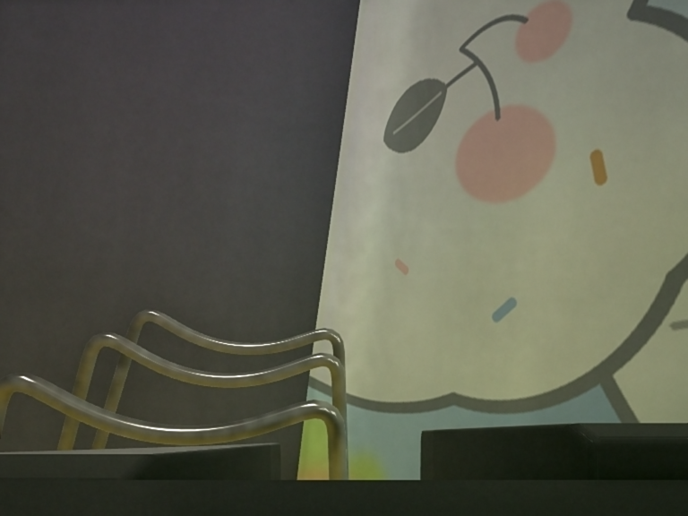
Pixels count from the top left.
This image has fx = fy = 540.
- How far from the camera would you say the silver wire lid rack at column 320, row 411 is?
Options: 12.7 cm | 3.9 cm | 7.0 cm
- 12.7 cm
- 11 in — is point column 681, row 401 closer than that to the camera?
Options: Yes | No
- Yes
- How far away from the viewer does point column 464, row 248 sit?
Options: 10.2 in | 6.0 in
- 10.2 in
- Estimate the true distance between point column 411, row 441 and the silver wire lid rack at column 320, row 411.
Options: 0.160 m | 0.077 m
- 0.160 m
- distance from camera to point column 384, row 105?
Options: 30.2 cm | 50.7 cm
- 30.2 cm
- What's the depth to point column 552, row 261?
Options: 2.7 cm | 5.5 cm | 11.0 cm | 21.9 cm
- 21.9 cm
